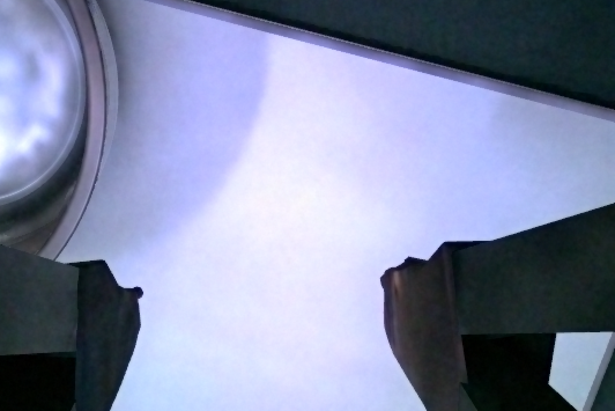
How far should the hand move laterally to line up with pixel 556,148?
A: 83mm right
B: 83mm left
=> A: 83mm right
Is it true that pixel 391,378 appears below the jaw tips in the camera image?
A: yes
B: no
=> A: yes
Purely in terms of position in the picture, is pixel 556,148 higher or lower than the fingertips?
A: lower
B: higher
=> B: higher
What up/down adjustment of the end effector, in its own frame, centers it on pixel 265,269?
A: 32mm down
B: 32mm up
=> A: 32mm down
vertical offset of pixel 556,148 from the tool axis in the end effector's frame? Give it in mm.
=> 6mm up
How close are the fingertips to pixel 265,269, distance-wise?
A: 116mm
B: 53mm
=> A: 116mm
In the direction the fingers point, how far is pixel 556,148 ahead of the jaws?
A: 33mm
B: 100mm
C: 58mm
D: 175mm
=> B: 100mm
